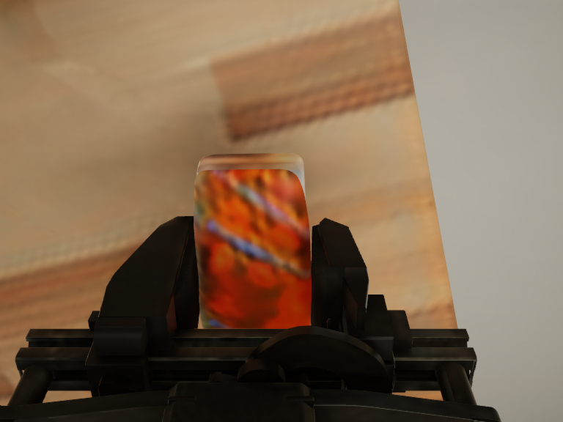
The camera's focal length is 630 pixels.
**Question:** does the spot at [225, 369] exceed 200 millimeters in distance from the camera
(Y/N)
**Answer:** N.

**Question:** At what distance from the camera does the spot at [176, 223] appear, in mm?
**Answer:** Around 168 millimeters.

**Question:** What depth does the camera see the spot at [284, 339] at, in mm?
**Answer:** About 120 millimeters.

**Question:** Say whether the spot at [34, 114] is located less than 150 millimeters from the camera that shot this. (Y/N)
**Answer:** N.

